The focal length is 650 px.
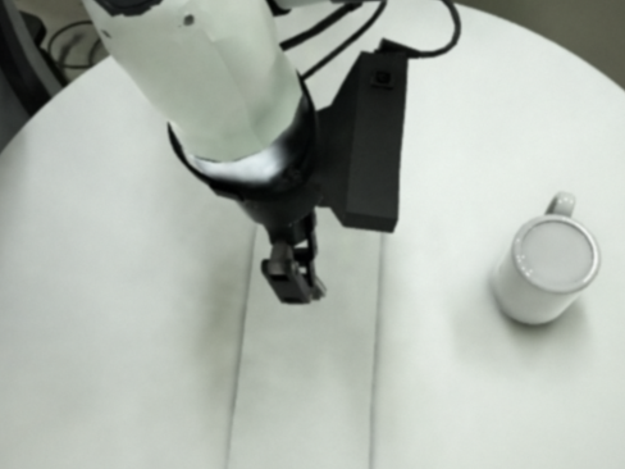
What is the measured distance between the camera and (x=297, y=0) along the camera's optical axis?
1.314 ft

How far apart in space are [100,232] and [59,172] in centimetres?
10.2

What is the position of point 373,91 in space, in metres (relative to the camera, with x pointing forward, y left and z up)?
(0.452, -0.041, 0.097)

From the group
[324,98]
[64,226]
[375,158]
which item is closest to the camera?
[375,158]

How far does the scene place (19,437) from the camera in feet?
2.15

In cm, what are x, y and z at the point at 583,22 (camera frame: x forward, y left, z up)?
(178.8, -72.1, 56.1)

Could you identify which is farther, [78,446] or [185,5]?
[78,446]

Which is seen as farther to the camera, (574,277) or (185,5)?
(574,277)

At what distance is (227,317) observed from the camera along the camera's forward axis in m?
0.70

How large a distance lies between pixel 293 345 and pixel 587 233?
310 mm

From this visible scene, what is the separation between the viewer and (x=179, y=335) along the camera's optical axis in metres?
0.69

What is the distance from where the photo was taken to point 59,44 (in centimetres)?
184.8

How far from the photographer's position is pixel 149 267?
731mm

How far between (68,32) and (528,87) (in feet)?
4.83

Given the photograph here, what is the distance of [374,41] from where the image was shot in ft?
2.79

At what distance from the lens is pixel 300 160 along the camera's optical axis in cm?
43.0

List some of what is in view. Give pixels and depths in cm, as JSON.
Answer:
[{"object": "white mug", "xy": [564, 264], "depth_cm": 60.8}]

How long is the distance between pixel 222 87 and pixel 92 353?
443mm
